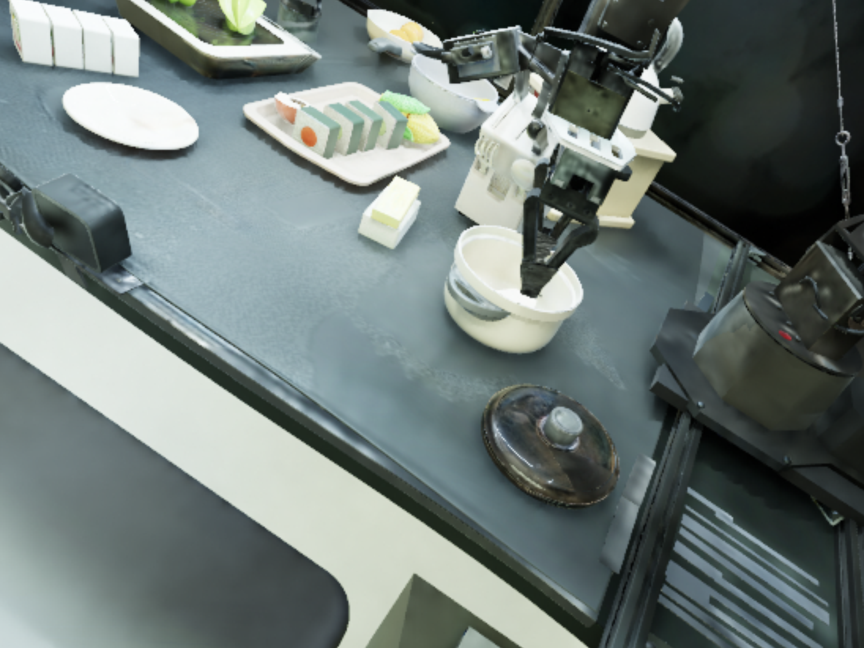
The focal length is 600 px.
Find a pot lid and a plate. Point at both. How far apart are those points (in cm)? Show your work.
Pot lid: at (535, 442), depth ≈ 43.5 cm
Plate: at (177, 130), depth ≈ 54.0 cm
Offset in the image plane ≈ 41.4 cm
Depth offset = 54.0 − 43.5 = 10.5 cm
Distance = √(offset in the image plane² + depth offset²) = √(41.4² + 10.5²) = 42.7 cm
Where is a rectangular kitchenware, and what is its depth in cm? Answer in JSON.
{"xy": [276, 55], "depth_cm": 66.3}
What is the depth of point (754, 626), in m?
0.425
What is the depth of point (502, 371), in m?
0.503
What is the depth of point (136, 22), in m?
0.628
